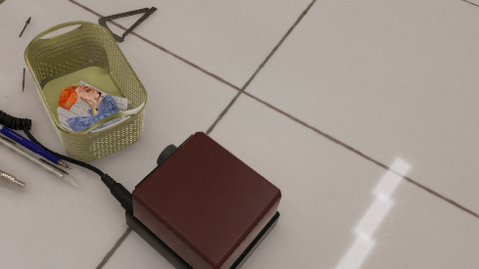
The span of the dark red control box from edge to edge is 6 inches.
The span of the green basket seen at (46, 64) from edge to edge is 5 inches.
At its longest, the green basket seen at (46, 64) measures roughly 8 inches.
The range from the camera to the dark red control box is 25 inches.
